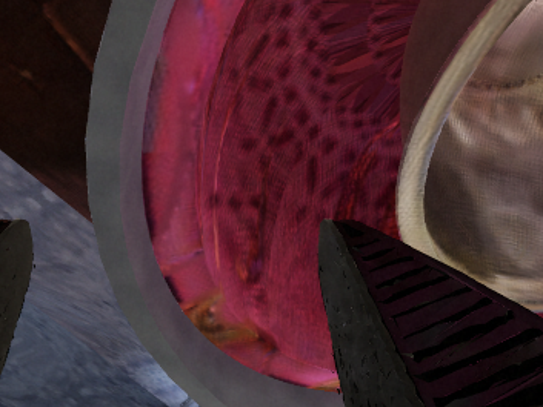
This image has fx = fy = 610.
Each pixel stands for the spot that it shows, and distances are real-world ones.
**Give me the direct distance from pixel (96, 205) to pixel (179, 244).**
~1.1 in.

**For this image, determine the depth of pixel (329, 294).**
~3.9 in.

**I want to know how far pixel (179, 244) is from the camera.**
~6.7 in.

**Find the depth of pixel (426, 109).**
~6.1 in.

**How far away from the viewer does pixel (497, 17) sit?**
~5.5 in.

**distance camera pixel (531, 151)**
~10.6 in.

